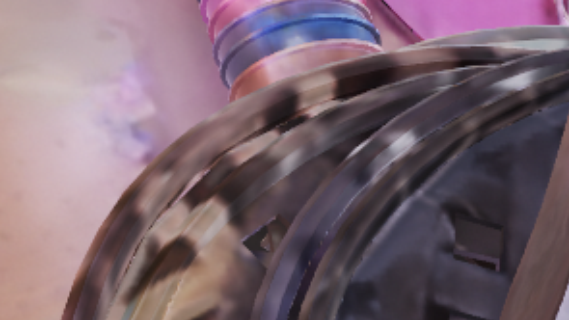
| range to the point at (x=222, y=299) | 1.58 metres |
| range to the woven tray at pixel (x=95, y=317) | 1.56 metres |
| range to the point at (x=317, y=0) | 1.74 metres |
| range to the point at (x=336, y=114) | 1.63 metres |
| range to the point at (x=170, y=265) | 1.58 metres |
| range to the point at (x=332, y=301) | 1.57 metres |
| camera-to-point at (x=203, y=143) distance | 1.62 metres |
| the point at (x=209, y=234) observed depth | 1.59 metres |
